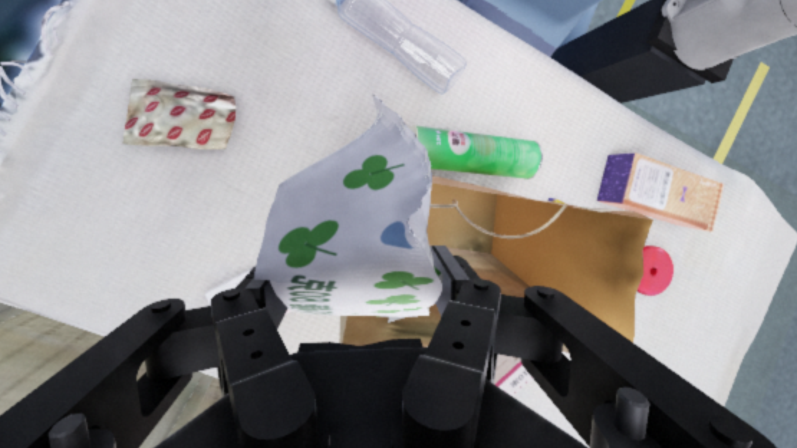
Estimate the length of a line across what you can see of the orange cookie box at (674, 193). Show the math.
Actual span ≈ 20.7 cm
Endpoints: (603, 173), (719, 207)
Span in pixels = sqrt((719 - 603)^2 + (207 - 173)^2) = 121 px
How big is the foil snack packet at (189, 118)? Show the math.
Actual span ≈ 14.4 cm
Endpoints: (128, 110), (234, 125)
Span in pixels = sqrt((234 - 128)^2 + (125 - 110)^2) = 107 px
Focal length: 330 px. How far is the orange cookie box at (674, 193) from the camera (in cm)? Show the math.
Distance = focal length * actual span / span in pixels = 330 * 20.7 / 121 = 56.5 cm
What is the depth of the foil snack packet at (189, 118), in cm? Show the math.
Distance = focal length * actual span / span in pixels = 330 * 14.4 / 107 = 44.4 cm
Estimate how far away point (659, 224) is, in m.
0.636
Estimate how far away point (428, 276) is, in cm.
11.6
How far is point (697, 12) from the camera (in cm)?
56.8
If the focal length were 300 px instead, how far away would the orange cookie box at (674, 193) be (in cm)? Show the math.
Distance = focal length * actual span / span in pixels = 300 * 20.7 / 121 = 51.3 cm
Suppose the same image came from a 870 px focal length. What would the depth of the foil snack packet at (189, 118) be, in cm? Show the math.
Distance = focal length * actual span / span in pixels = 870 * 14.4 / 107 = 117.1 cm
